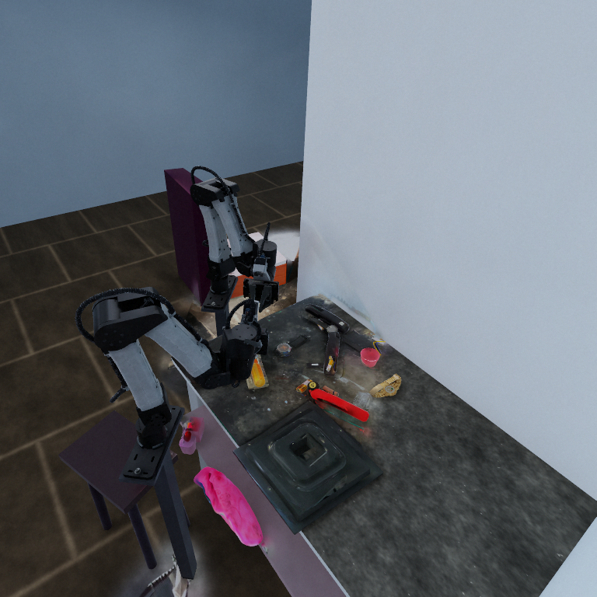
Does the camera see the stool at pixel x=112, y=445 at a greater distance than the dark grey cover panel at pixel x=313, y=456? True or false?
True
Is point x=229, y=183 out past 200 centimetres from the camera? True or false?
False
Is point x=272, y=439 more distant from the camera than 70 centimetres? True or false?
True
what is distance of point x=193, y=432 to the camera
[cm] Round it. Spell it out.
One hundred twenty-two centimetres
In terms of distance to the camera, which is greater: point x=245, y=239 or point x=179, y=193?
Point x=179, y=193
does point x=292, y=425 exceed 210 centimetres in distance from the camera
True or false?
False
